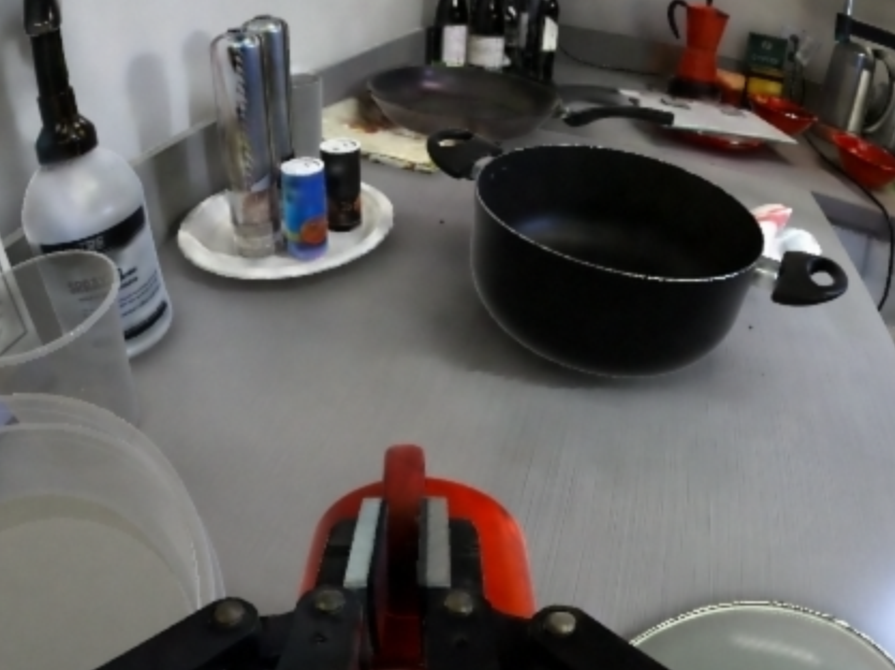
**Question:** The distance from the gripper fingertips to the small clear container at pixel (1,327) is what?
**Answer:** 34.5 centimetres

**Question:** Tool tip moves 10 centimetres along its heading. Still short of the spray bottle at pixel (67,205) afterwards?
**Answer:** Yes

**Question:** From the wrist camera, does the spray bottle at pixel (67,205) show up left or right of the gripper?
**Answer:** Left

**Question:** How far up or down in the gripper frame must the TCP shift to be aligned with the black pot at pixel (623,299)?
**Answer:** Up 0.5 centimetres

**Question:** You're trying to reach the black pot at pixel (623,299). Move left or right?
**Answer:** Right

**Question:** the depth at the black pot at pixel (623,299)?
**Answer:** 36.0 centimetres

